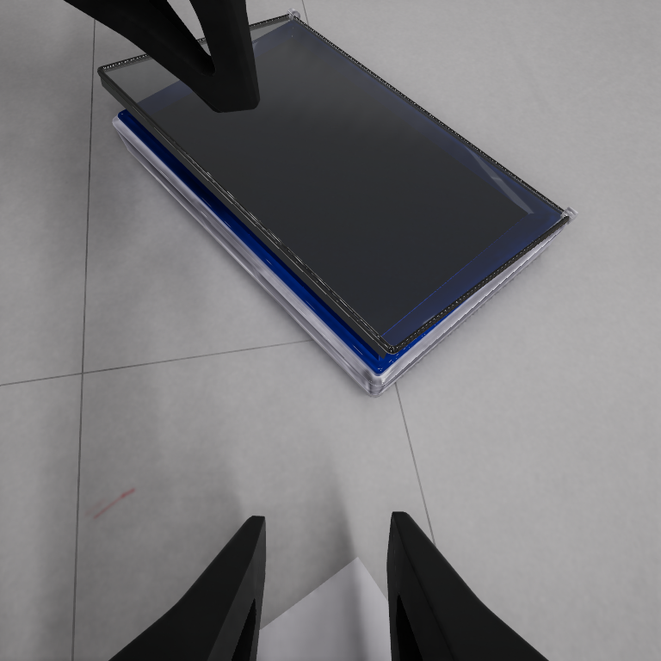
In this picture, pixel x=88, y=7 is left of the gripper or right? -> Pixel x=88, y=7? left.
Estimate the straight-line distance from the gripper tips to pixel x=287, y=638. -> It measures 3.9 centimetres.
Along the approach direction, how far must the gripper still advance to reach pixel x=88, y=7? -> About 7.7 centimetres, forward only.
how much do we translate the arm in the plane perpendicular to the gripper's axis to target pixel x=116, y=28 -> Translate 5.8 centimetres left and 9.9 centimetres up.
Camera-to-pixel x=116, y=28 range? -> It's 14.4 centimetres away.
